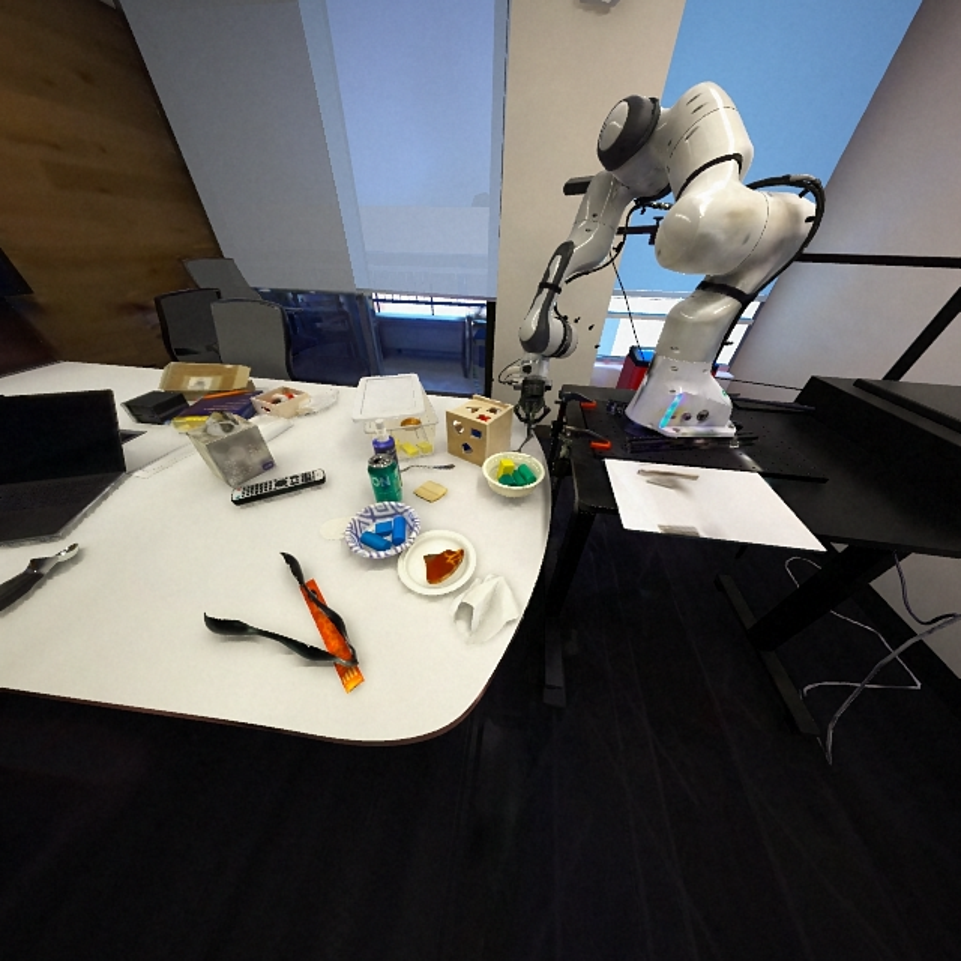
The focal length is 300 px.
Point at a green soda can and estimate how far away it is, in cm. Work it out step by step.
Pixel: (388, 487)
Edge pixels: (379, 453), (388, 501)
Size in pixels = √((388 − 379)² + (501 − 453)²) = 49 px
Actual size ≈ 11.1 cm
Distance from the camera = focal length × actual size / size in pixels = 300 × 11.1 / 49 = 68.0 cm
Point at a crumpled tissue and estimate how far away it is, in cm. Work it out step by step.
Pixel: (476, 617)
Edge pixels: (455, 622), (511, 594)
Size in pixels = √((511 − 455)² + (622 − 594)²) = 63 px
Actual size ≈ 10.9 cm
Distance from the camera = focal length × actual size / size in pixels = 300 × 10.9 / 63 = 51.9 cm
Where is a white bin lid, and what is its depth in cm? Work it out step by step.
Pixel: (370, 395)
Edge pixels: (354, 400), (421, 394)
Size in pixels = √((421 − 354)² + (400 − 394)²) = 67 px
Actual size ≈ 20.0 cm
Distance from the camera = focal length × actual size / size in pixels = 300 × 20.0 / 67 = 89.6 cm
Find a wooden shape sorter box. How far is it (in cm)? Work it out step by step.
Pixel: (494, 428)
Edge pixels: (446, 430), (512, 430)
Size in pixels = 512 − 446 = 66 px
Actual size ≈ 19.2 cm
Distance from the camera = focal length × actual size / size in pixels = 300 × 19.2 / 66 = 87.3 cm
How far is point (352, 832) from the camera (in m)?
0.819
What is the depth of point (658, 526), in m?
0.497
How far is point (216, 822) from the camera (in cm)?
83.0
